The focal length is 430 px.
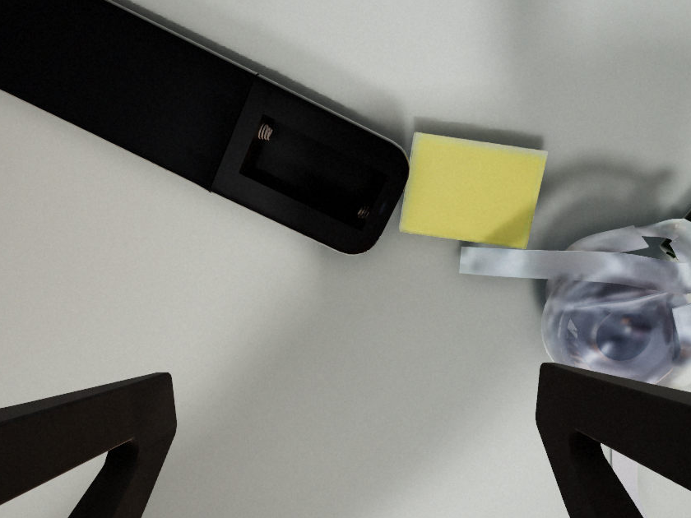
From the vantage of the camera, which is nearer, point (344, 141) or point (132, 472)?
point (132, 472)

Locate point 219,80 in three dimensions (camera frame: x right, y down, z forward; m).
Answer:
(-0.042, -0.060, 0.143)

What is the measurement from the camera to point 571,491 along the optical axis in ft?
0.245

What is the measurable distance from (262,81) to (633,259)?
0.451 ft

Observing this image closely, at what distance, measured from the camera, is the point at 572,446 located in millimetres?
75

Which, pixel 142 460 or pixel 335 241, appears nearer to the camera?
pixel 142 460

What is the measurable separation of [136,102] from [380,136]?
8.4 cm

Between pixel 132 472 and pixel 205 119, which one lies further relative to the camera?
pixel 205 119

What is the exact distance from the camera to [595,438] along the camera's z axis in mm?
67

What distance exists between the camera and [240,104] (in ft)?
0.468

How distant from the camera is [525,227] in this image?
16.0cm

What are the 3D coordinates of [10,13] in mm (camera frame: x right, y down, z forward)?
(-111, -82, 145)

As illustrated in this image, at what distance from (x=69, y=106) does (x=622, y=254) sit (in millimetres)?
195

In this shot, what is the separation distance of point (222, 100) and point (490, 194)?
0.102m

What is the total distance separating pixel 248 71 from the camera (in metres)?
0.141

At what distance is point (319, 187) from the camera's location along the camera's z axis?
0.525 feet

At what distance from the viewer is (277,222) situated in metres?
0.154
